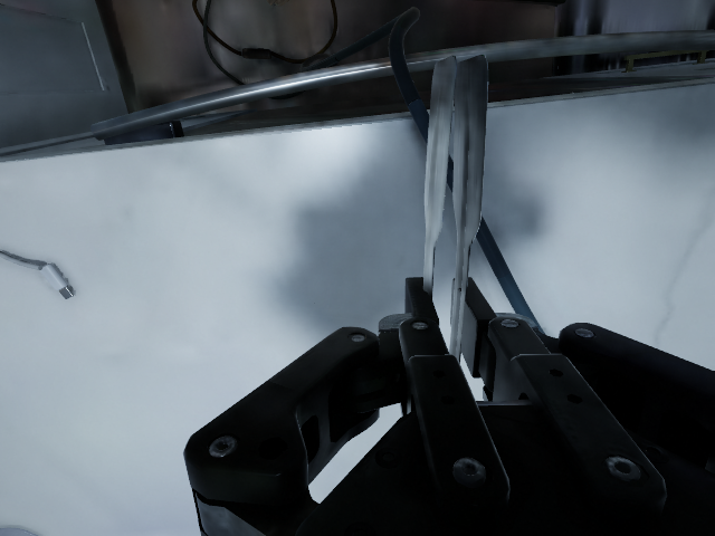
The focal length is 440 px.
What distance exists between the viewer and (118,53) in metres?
1.042

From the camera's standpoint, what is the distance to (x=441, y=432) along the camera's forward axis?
0.261 feet

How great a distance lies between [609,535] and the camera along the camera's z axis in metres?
0.067

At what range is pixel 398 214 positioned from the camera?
255mm

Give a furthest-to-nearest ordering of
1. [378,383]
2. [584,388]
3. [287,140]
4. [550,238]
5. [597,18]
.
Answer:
[597,18] → [550,238] → [287,140] → [378,383] → [584,388]

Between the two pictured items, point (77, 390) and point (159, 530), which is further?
point (159, 530)

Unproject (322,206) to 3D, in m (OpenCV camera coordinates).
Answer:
(-0.020, -0.036, 0.253)

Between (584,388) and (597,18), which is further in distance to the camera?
(597,18)

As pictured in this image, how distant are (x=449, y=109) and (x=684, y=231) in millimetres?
224

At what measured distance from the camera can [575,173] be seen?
246 mm

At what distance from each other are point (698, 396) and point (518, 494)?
2.06 inches

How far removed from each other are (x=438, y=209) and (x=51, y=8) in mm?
934

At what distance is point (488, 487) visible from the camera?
68 mm

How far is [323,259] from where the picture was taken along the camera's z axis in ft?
0.873

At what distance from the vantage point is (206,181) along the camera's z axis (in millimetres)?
247

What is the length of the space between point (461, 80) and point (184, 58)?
3.637ft

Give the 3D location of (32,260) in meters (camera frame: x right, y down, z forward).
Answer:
(-0.197, -0.004, 0.266)
